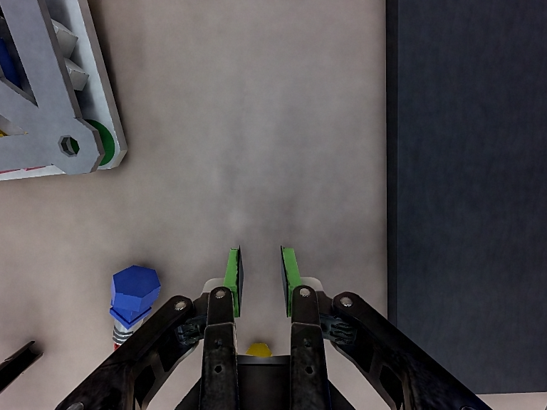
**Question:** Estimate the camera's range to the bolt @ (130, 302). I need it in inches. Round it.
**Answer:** The depth is 6 in.

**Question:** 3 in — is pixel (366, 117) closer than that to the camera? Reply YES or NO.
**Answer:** NO

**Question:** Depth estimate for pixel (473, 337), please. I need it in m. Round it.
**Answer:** Maybe 0.19 m.

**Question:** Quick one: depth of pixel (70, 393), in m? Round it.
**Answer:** Approximately 0.07 m.

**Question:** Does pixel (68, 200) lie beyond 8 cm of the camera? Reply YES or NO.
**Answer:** YES

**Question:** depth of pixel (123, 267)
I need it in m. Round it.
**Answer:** 0.18 m from the camera.

